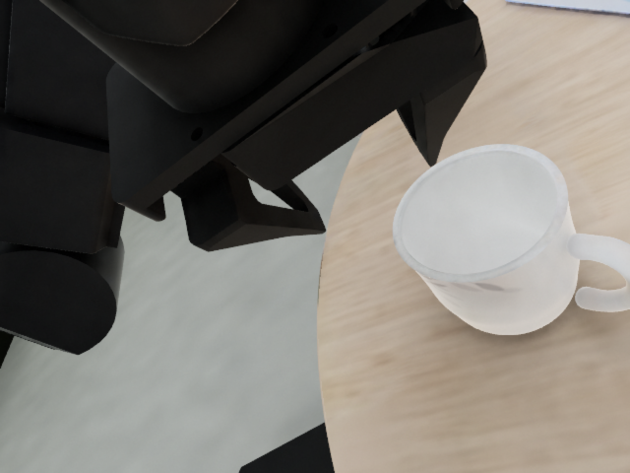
Query: Estimate the true distance between the white mug near x=497, y=253 and the surface at x=420, y=216.
A. 3.0 inches
B. 1.9 inches
C. 4.9 inches
Result: A. 3.0 inches
Query: need distance the surface at x=419, y=179 to the surface at x=313, y=449
A. 60.1 inches
B. 31.6 inches
Result: B. 31.6 inches
Query: Is the white mug near x=497, y=253 nearer the camera than the surface at x=392, y=269 is?
A. No
B. Yes
Result: B. Yes
Query: How much distance separates the camera from the surface at x=409, y=140?
A. 16.9 inches
B. 10.9 inches
C. 41.0 inches
D. 26.4 inches
Result: A. 16.9 inches
Query: Could you estimate how far the surface at x=594, y=131 is from the camera?
A. 12.2 inches
B. 4.3 inches
C. 7.2 inches
Result: A. 12.2 inches
